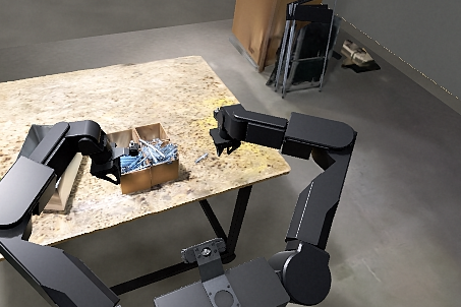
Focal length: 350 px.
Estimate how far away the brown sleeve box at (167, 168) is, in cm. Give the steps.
Actual size ≈ 11.2 cm
Edge pixels: (150, 174), (178, 166)
Size in pixels = √((178 − 150)² + (174 − 166)²) = 29 px
Distance = focal length × actual size ÷ size in pixels = 350 × 11.2 ÷ 29 = 135.2 cm
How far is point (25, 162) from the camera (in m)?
0.757
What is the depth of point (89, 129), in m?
0.872
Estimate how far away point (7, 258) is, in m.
0.706
